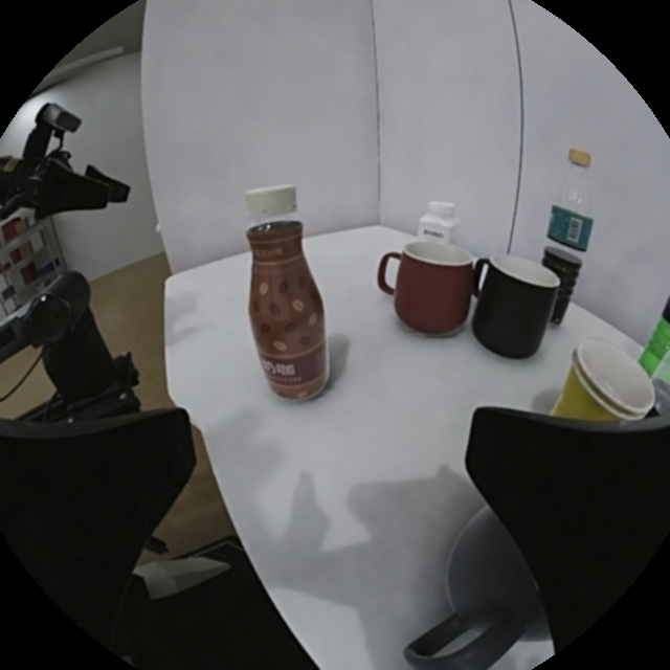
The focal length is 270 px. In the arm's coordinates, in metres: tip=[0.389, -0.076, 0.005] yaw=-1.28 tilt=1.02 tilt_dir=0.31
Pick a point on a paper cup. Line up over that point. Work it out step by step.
Paper cup: pixel (632, 391)
Where the gripper would land: (341, 527)
Gap right in the picture ≈ 0.212 m
Gap up in the picture ≈ 0.018 m
Picture right, in the arm's axes = (cos(yaw), sin(yaw)) = (cos(-1.28), sin(-1.28)) = (0.287, -0.958)
Picture up, in the arm's axes = (-sin(yaw), cos(yaw)) = (0.958, 0.287)
Move = gap right × picture right + gap up × picture up = 0.212 × (0.287, -0.958) + 0.018 × (0.958, 0.287) = (0.078, -0.198) m
New position = tip + move = (0.389, -0.076) + (0.078, -0.198) = (0.467, -0.274) m
Length of the move = √(0.078² + (-0.198)²) = 0.213 m
Already lined up (within 0.02 m)? 0.213 ≥ 0.02, so no
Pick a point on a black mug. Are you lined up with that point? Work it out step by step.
Black mug: pixel (531, 299)
Where the gripper would land: (341, 527)
Gap right in the picture ≈ 0.185 m
Gap up in the picture ≈ 0.144 m
Picture right, in the arm's axes = (cos(yaw), sin(yaw)) = (cos(-1.28), sin(-1.28)) = (0.287, -0.958)
Picture up, in the arm's axes = (-sin(yaw), cos(yaw)) = (0.958, 0.287)
Move = gap right × picture right + gap up × picture up = 0.185 × (0.287, -0.958) + 0.144 × (0.958, 0.287) = (0.191, -0.136) m
New position = tip + move = (0.389, -0.076) + (0.191, -0.136) = (0.580, -0.212) m
Length of the move = √(0.191² + (-0.136)²) = 0.234 m
Lined up (within 0.02 m)? 0.234 ≥ 0.02, so no
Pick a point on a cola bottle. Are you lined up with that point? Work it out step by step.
Cola bottle: pixel (563, 219)
Where the gripper would land: (341, 527)
Gap right in the picture ≈ 0.277 m
Gap up in the picture ≈ 0.214 m
Picture right, in the arm's axes = (cos(yaw), sin(yaw)) = (cos(-1.28), sin(-1.28)) = (0.287, -0.958)
Picture up, in the arm's axes = (-sin(yaw), cos(yaw)) = (0.958, 0.287)
Move = gap right × picture right + gap up × picture up = 0.277 × (0.287, -0.958) + 0.214 × (0.958, 0.287) = (0.285, -0.204) m
New position = tip + move = (0.389, -0.076) + (0.285, -0.204) = (0.674, -0.280) m
Length of the move = √(0.285² + (-0.204)²) = 0.350 m
Lined up (within 0.02 m)? 0.350 ≥ 0.02, so no
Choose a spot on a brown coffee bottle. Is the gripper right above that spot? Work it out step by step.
Brown coffee bottle: pixel (274, 290)
Where the gripper would land: (341, 527)
Gap right in the picture ≈ -0.037 m
Gap up in the picture ≈ 0.107 m
Picture right, in the arm's axes = (cos(yaw), sin(yaw)) = (cos(-1.28), sin(-1.28)) = (0.287, -0.958)
Picture up, in the arm's axes = (-sin(yaw), cos(yaw)) = (0.958, 0.287)
Move = gap right × picture right + gap up × picture up = -0.037 × (0.287, -0.958) + 0.107 × (0.958, 0.287) = (0.092, 0.066) m
New position = tip + move = (0.389, -0.076) + (0.092, 0.066) = (0.481, -0.010) m
Length of the move = √(0.092² + 0.066²) = 0.113 m
Lined up (within 0.02 m)? 0.113 ≥ 0.02, so no
